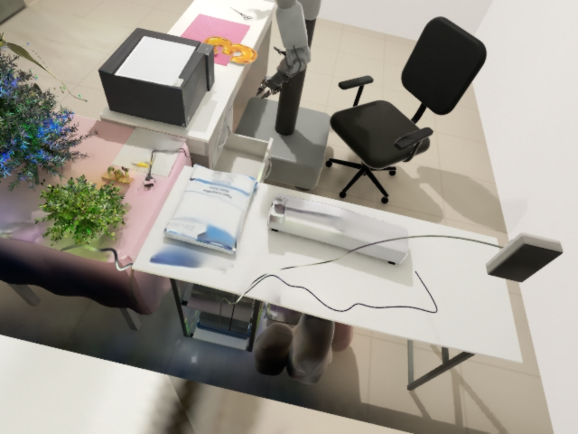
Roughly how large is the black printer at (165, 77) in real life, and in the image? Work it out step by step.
Actual size ≈ 44.8 cm
Endpoints: (102, 64), (211, 88)
Apparent size = sqrt((211 - 102)^2 + (88 - 64)^2) = 112 px
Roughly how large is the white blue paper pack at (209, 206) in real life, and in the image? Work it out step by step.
Actual size ≈ 23.5 cm
Endpoints: (180, 197), (244, 217)
Apparent size = sqrt((244 - 180)^2 + (217 - 197)^2) = 67 px
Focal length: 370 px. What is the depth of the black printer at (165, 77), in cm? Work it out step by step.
Depth = focal length * actual size / apparent size = 370 * 44.8 / 112 = 148.0 cm
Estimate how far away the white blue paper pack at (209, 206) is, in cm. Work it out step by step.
Depth = focal length * actual size / apparent size = 370 * 23.5 / 67 = 129.8 cm
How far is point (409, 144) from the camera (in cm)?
189.0
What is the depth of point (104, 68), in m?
1.363
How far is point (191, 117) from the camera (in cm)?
153.0
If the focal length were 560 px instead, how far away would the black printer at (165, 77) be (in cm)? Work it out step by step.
Depth = focal length * actual size / apparent size = 560 * 44.8 / 112 = 224.0 cm
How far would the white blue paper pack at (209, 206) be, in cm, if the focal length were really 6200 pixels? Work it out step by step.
Depth = focal length * actual size / apparent size = 6200 * 23.5 / 67 = 2174.6 cm
